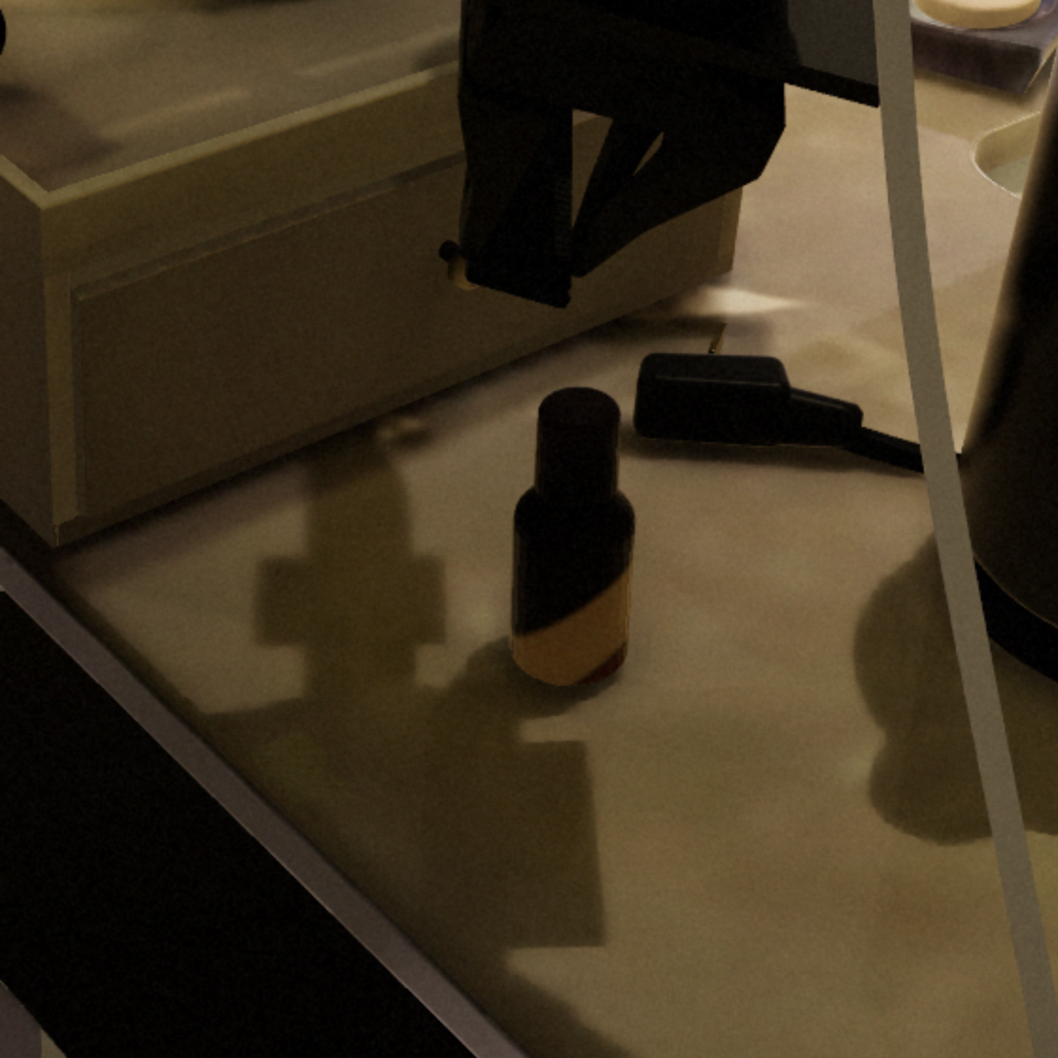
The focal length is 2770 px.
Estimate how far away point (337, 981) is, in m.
0.909
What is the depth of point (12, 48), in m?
0.779
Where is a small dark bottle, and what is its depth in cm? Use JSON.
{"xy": [594, 552], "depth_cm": 70.6}
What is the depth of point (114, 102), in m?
0.759
